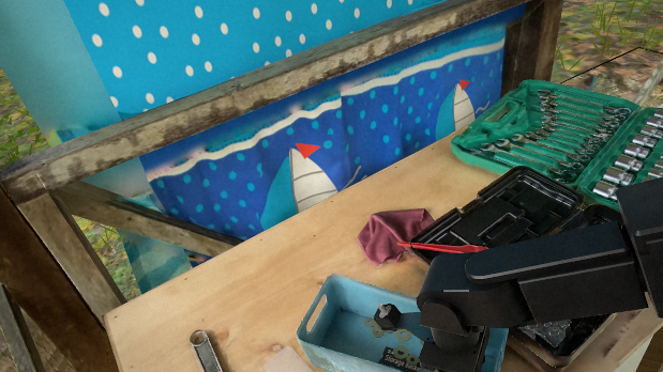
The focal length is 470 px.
Tell me the distance between the camera and the surface at <433, 21>. In mm, please. Number only.
Answer:
967
Where along the depth axis is the surface at <525, 298>, counting from the camera in mm? Number only.
Answer:
465
Determine whether the surface at <428, 299> or the surface at <658, 370> is closer to the camera.
Answer:
surface at <428, 299>
What's the distance to the surface at <105, 211> from the camera position in mm? Number only.
Answer:
880
